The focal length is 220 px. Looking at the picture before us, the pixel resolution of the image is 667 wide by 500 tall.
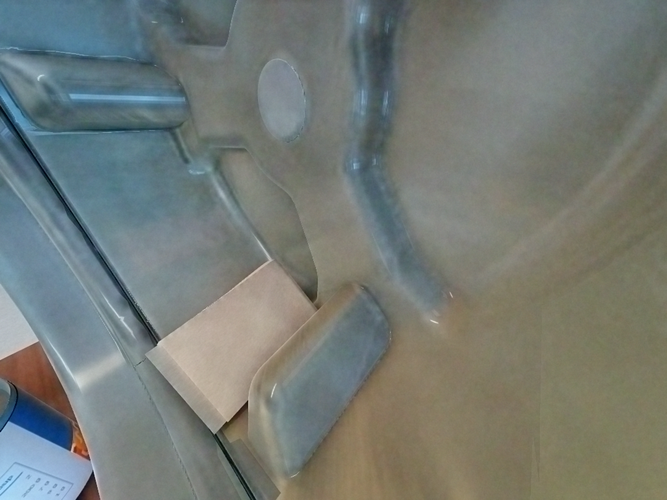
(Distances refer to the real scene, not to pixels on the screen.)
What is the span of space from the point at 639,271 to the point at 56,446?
0.265 metres

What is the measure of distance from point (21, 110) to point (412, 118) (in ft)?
0.608

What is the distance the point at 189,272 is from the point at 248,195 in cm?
6.6

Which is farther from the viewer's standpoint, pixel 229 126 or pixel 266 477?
pixel 229 126

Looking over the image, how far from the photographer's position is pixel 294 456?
0.067m

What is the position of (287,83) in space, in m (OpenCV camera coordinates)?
(-0.017, -0.062, 0.083)

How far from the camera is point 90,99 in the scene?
0.356ft

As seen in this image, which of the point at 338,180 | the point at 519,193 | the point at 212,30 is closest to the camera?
the point at 519,193

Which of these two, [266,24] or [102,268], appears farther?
[102,268]

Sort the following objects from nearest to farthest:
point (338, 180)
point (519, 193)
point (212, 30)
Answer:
point (519, 193) → point (338, 180) → point (212, 30)

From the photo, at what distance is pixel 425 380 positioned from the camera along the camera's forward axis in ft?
0.232

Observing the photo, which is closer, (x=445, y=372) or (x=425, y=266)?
(x=445, y=372)

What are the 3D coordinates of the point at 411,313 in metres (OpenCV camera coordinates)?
(0.032, 0.026, 0.091)

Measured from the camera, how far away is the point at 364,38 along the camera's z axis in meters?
0.065

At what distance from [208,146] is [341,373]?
0.154 metres

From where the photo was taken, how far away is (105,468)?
0.311 feet

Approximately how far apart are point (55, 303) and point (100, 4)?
0.159m

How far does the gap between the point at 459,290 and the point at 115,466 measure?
0.531ft

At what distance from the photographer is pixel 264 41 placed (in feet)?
0.270

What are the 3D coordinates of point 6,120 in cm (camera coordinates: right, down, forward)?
(-16.2, -6.4, 11.1)

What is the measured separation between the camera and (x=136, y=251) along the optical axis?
0.459ft

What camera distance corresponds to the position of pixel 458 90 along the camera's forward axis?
0.213 feet

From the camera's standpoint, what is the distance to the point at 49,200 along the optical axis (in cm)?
12.1
